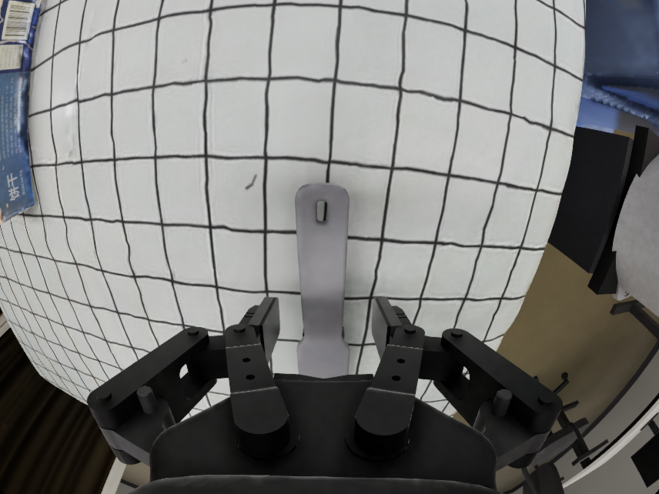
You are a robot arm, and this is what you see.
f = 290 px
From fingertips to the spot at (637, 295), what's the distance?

~30.9 cm

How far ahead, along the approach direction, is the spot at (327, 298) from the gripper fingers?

~0.8 cm

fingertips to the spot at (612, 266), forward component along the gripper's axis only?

~3.4 cm

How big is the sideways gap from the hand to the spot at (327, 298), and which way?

right: 0.1 cm

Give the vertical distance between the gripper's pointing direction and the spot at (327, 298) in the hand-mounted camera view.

up: 0.8 cm

